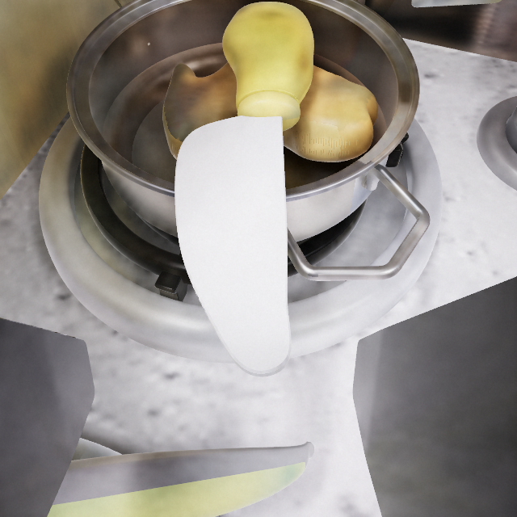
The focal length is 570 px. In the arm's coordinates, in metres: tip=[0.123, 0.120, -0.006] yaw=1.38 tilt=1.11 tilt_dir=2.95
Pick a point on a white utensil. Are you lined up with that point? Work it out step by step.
White utensil: pixel (224, 270)
Where the gripper would land if lowered straight down: (234, 465)
Error right in the picture ~ 0.000 m
Error up in the picture ~ 0.023 m
Picture right, in the arm's axes = (cos(yaw), sin(yaw)) = (cos(1.38), sin(1.38)) = (0.190, 0.982)
Picture up, in the arm's axes = (-sin(yaw), cos(yaw)) = (-0.982, 0.190)
Move = error right * picture right + error up * picture up = 0.000 * (0.190, 0.982) + 0.023 * (-0.982, 0.190) = (-0.023, 0.004) m
Goal = tip + move = (0.123, 0.120) + (-0.023, 0.004) = (0.100, 0.124) m
Length of the move = sqrt((-0.023)**2 + 0.004**2) = 0.023 m
Lined up (within 0.02 m)? 0.023 >= 0.02, so no
